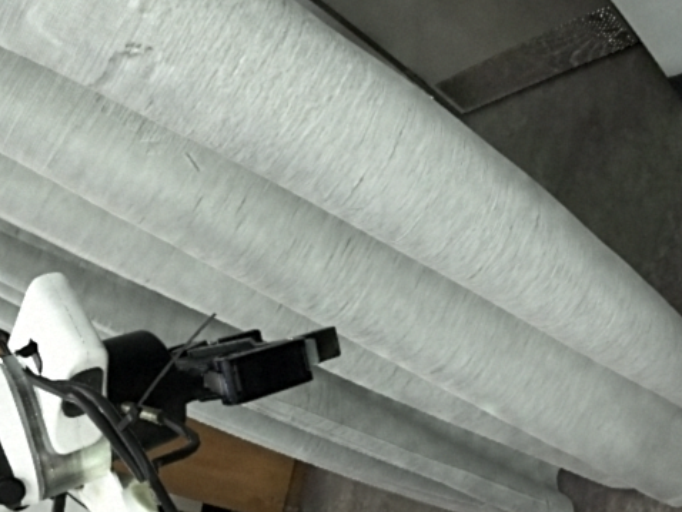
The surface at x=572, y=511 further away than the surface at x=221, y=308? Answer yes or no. yes
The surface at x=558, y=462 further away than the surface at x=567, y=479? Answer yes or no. no
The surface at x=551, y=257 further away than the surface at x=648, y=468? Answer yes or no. no
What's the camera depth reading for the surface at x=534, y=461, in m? It's about 1.49 m away.
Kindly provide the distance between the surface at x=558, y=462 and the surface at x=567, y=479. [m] 0.39 m or so.
